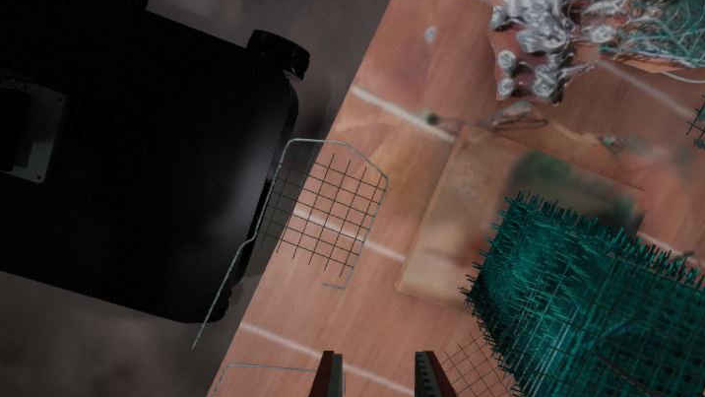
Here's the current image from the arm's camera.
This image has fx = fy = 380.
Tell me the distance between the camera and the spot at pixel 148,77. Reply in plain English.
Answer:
Estimated at 28.0 inches.
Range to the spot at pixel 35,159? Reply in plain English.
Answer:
Around 27.7 inches.
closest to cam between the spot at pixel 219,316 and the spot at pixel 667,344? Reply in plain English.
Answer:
The closer one is the spot at pixel 667,344.
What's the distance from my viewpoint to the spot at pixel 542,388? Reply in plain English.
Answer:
Around 7.7 inches.
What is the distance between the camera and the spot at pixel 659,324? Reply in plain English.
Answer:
7.5 inches.
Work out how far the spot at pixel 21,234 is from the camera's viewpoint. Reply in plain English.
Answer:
Maybe 28.9 inches.
